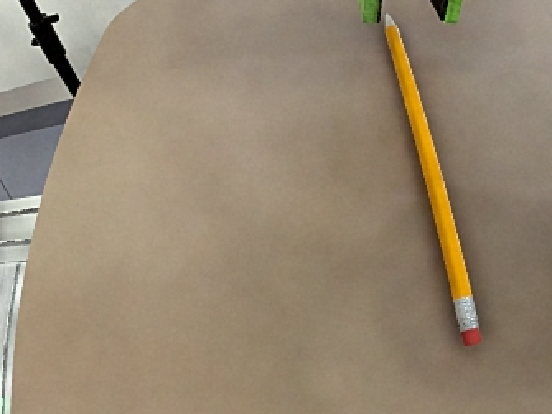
By my estimate, the surface at x=218, y=304 is 159 mm from the camera.
The range from the camera to the surface at x=472, y=188 is 167 mm.
Taking depth into account, the surface at x=185, y=81 and the surface at x=472, y=188 are 152 mm apart.
The estimated depth of the surface at x=185, y=81 from the camera is 218 mm.
The surface at x=416, y=378 appears at a camera distance of 135 mm.
The distance from the camera to the surface at x=188, y=233 comes out to 175 mm.
